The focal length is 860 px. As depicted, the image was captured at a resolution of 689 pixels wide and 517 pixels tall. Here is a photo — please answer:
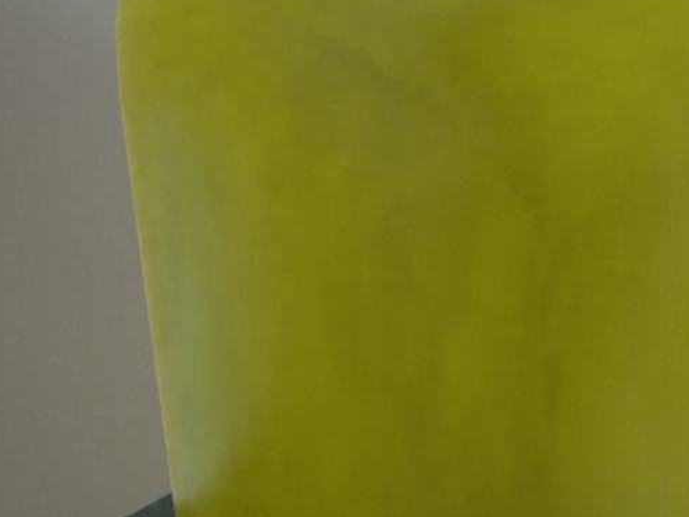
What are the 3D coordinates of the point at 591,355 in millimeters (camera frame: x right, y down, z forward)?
(13, 5, 44)

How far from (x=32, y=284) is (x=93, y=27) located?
0.892ft

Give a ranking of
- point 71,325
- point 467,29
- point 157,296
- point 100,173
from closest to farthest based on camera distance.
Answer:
point 467,29 < point 157,296 < point 71,325 < point 100,173

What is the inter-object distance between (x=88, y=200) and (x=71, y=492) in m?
0.176

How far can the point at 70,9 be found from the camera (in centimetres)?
58.7

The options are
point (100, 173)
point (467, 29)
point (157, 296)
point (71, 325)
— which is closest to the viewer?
point (467, 29)

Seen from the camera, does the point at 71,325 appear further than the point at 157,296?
Yes

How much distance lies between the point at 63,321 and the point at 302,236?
1.153 feet

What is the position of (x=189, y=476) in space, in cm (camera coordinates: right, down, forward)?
(-1.2, 1.7, 6.6)

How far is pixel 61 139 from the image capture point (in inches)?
18.47

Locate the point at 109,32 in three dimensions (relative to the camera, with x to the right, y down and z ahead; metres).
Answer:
(-0.162, -0.155, 0.601)

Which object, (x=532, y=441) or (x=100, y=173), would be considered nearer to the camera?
(x=532, y=441)

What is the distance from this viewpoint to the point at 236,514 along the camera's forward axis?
0.199 ft

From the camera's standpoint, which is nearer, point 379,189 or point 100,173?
point 379,189

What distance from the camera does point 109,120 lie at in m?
0.516

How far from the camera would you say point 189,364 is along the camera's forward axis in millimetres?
59

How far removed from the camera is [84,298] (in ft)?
1.296

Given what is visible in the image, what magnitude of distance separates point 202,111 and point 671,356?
0.094 ft

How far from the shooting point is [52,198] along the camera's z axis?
0.429 m

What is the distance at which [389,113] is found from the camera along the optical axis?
4.2 centimetres

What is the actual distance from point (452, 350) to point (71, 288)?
0.372 meters

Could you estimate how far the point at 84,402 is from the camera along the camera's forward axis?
35.3 cm
